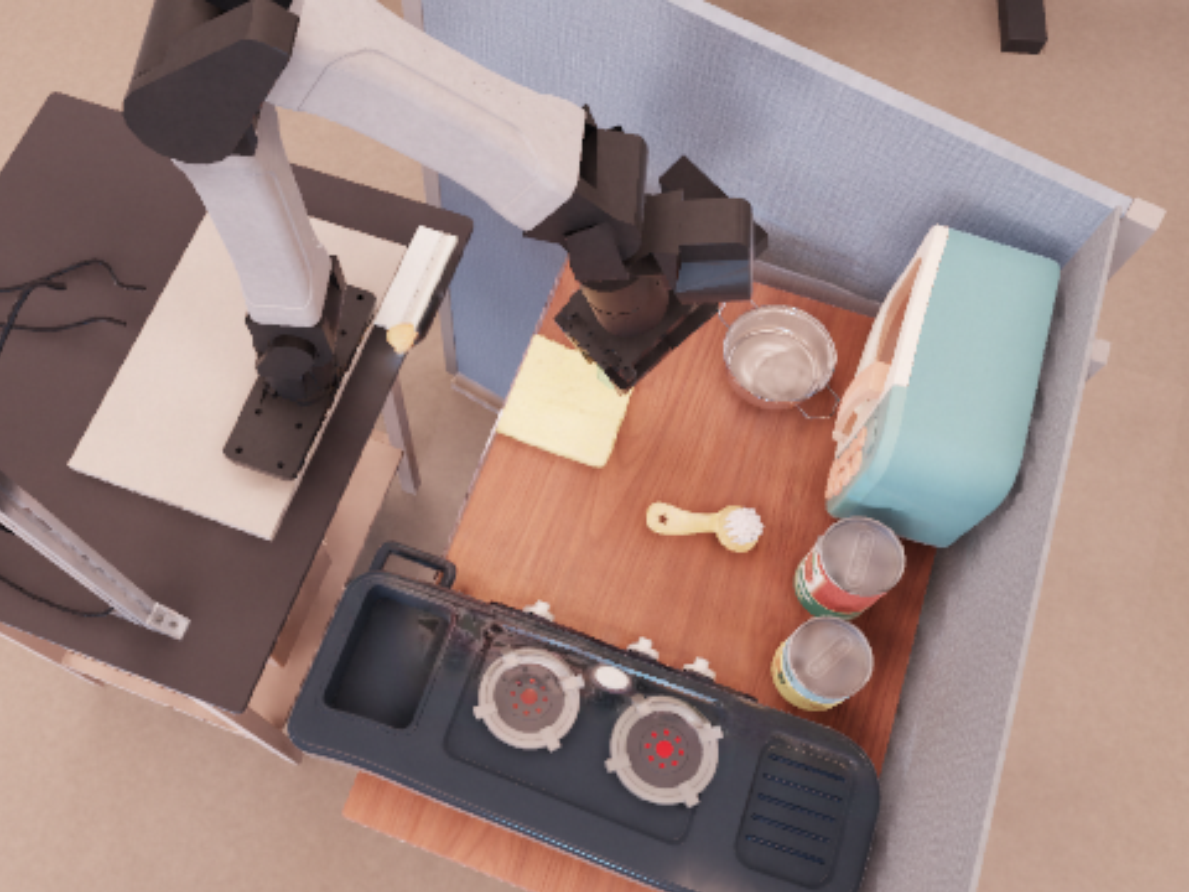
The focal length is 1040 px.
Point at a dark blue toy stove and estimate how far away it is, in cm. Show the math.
Pixel: (764, 818)
Edges: (324, 637), (871, 849)
Apparent size = √((871 - 324)² + (849 - 637)²) = 587 px
Actual size ≈ 44.8 cm
Distance from the camera = focal length × actual size / apparent size = 1040 × 44.8 / 587 = 79.4 cm
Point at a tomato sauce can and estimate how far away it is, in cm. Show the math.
Pixel: (818, 595)
Edges: (795, 570), (861, 613)
Apparent size = √((861 - 795)² + (613 - 570)²) = 79 px
Actual size ≈ 6.4 cm
Distance from the camera = focal length × actual size / apparent size = 1040 × 6.4 / 79 = 84.3 cm
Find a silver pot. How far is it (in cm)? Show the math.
Pixel: (801, 365)
Edges: (726, 362), (834, 357)
Apparent size = √((834 - 726)² + (362 - 357)²) = 108 px
Actual size ≈ 9.5 cm
Distance from the camera = focal length × actual size / apparent size = 1040 × 9.5 / 108 = 91.5 cm
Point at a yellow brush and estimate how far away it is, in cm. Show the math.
Pixel: (739, 538)
Edges: (646, 510), (760, 533)
Apparent size = √((760 - 646)² + (533 - 510)²) = 116 px
Actual size ≈ 9.8 cm
Distance from the camera = focal length × actual size / apparent size = 1040 × 9.8 / 116 = 87.9 cm
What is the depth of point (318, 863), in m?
1.513
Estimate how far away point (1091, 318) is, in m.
0.746
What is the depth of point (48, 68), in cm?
202.5
